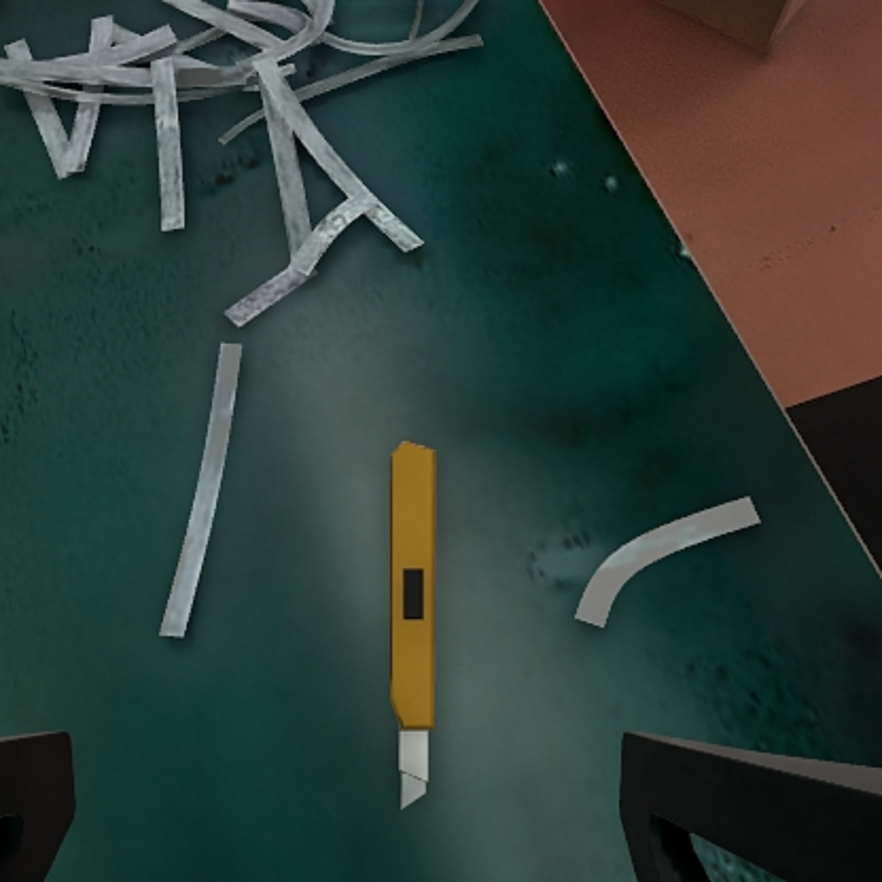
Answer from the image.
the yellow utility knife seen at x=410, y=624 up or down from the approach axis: Down
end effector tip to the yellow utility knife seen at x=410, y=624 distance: 14 cm
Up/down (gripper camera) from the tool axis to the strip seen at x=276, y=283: Up
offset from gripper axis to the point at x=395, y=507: Right by 0 cm and up by 2 cm
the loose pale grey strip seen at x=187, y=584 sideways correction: Left by 7 cm
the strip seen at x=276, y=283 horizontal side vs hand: Left
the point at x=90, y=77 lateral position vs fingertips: Left by 14 cm
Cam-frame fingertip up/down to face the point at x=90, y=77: Up
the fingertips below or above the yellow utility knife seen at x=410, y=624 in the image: Below
